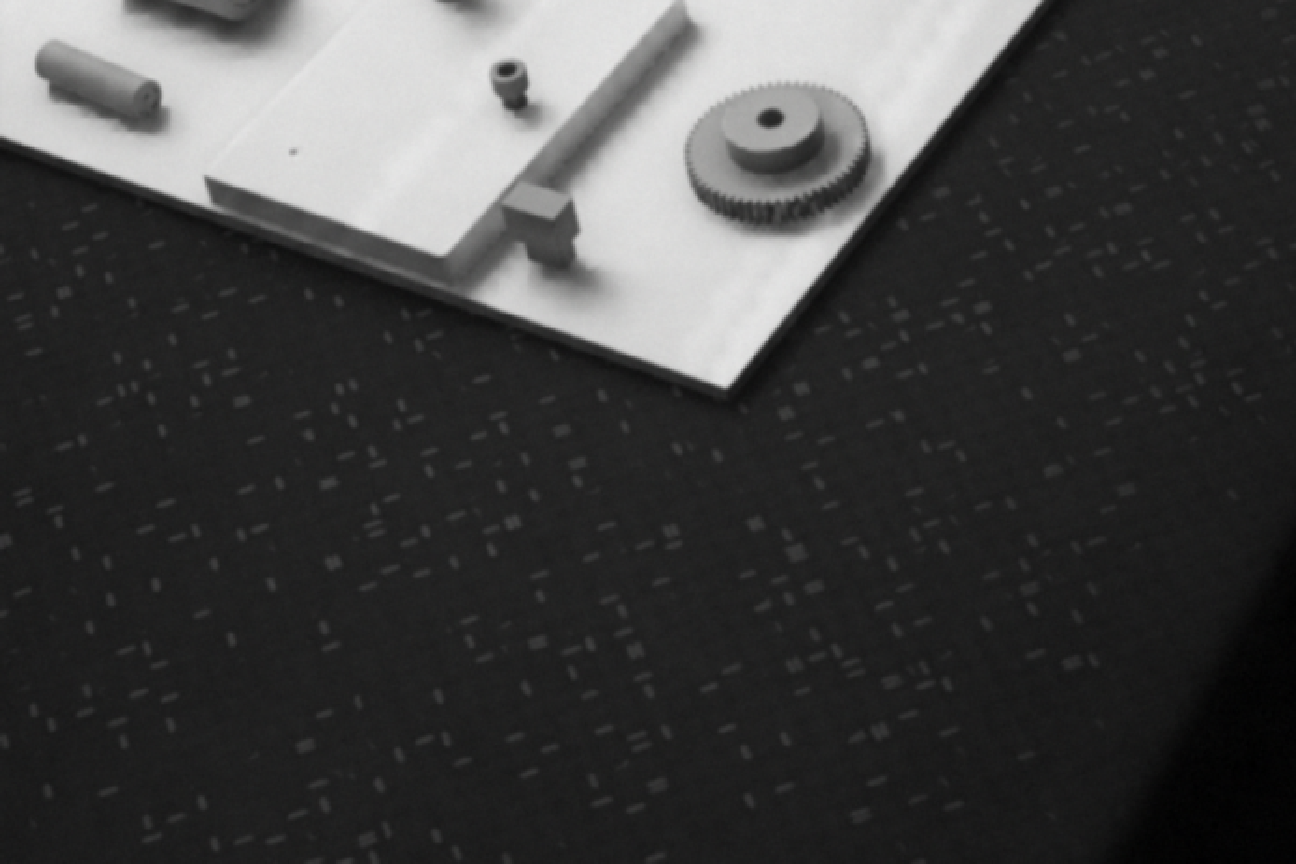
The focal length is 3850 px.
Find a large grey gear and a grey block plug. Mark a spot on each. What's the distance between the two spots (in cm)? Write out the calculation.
Large grey gear: at (777, 127), depth ≈ 129.2 cm
Grey block plug: at (555, 215), depth ≈ 126.7 cm
Gap across the image ≈ 7.9 cm
Depth gap = 129.2 - 126.7 = 2.5 cm
Distance = sqrt(gap across the image^2 + depth gap^2) = sqrt(7.9^2 + 2.5^2) = 8.3 cm
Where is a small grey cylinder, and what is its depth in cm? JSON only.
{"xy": [120, 96], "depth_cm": 137.1}
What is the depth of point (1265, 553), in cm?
115.2
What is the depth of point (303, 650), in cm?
118.3
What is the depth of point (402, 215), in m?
1.297
